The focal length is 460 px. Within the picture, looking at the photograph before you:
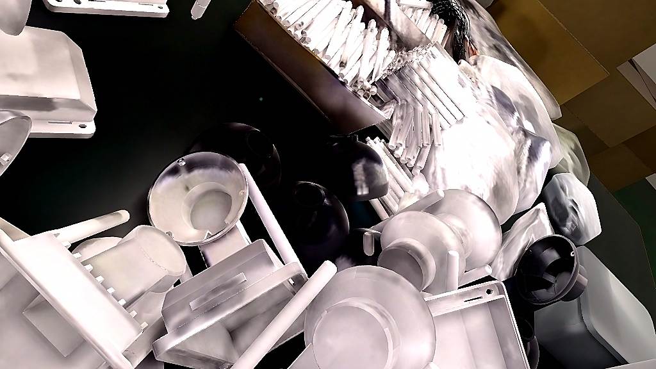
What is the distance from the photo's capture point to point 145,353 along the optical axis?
0.861 ft

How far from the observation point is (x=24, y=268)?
20.6 centimetres

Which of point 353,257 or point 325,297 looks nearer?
point 325,297

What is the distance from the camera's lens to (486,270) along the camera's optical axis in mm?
425

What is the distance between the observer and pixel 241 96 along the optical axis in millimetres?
560

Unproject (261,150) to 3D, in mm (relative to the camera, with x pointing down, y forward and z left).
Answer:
(-38, 513, 75)

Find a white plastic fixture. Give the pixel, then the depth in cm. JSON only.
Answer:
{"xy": [380, 320], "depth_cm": 25.5}

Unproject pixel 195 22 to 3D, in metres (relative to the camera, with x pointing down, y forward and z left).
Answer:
(-0.202, 0.572, 0.165)

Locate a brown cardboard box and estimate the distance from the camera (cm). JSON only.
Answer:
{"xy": [293, 69], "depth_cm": 62.1}

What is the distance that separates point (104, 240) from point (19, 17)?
0.15 meters

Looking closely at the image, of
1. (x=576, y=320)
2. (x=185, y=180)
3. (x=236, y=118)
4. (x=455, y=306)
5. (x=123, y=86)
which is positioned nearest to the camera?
(x=455, y=306)

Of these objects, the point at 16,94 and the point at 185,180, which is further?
the point at 185,180

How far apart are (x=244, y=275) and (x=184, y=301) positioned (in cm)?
3.8

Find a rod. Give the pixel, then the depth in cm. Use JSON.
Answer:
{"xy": [357, 20], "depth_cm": 68.1}

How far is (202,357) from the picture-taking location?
12.69 inches

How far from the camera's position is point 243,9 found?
0.65 metres

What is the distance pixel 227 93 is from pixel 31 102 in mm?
223

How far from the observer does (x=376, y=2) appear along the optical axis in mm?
720

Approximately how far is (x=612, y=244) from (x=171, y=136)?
3.673 feet

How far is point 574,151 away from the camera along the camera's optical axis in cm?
111.6
